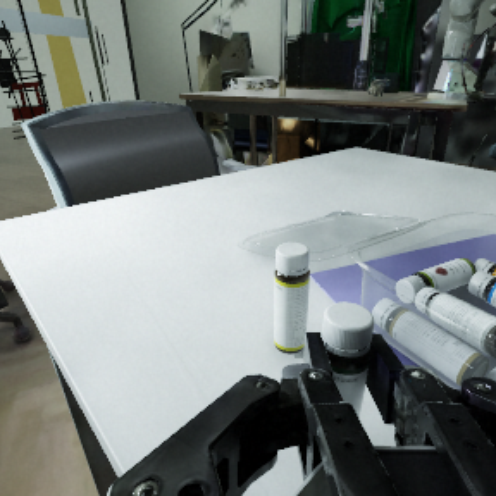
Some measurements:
The left-right offset of the white bottle @ (495,295) with respect to the end effector is 14.6 cm right.
The along-axis distance from the fingertips to the white bottle @ (495,295) works out to 12.0 cm.
